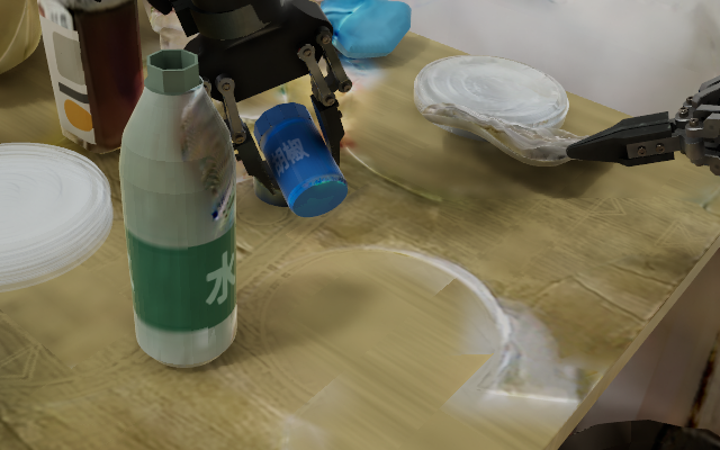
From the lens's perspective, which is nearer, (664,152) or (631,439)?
(664,152)

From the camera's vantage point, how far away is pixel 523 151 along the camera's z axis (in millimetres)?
619

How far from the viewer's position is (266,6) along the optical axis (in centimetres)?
45.7

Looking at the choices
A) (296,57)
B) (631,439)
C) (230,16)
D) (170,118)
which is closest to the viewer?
(170,118)

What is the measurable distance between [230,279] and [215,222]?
0.153 feet

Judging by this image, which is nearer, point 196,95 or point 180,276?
point 196,95

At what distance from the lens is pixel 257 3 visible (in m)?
0.452

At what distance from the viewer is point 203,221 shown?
1.366 feet

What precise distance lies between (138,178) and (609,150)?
0.269m

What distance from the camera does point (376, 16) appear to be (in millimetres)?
808

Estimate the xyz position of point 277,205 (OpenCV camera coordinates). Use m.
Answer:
(-0.061, -0.015, 0.615)

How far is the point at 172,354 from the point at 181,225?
0.300 feet

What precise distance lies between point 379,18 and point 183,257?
452mm

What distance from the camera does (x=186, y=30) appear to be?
469 mm

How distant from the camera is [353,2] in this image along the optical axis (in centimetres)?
81.7

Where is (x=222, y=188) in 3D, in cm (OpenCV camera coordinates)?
(-6.9, -1.8, 41.5)

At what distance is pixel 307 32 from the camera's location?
489 millimetres
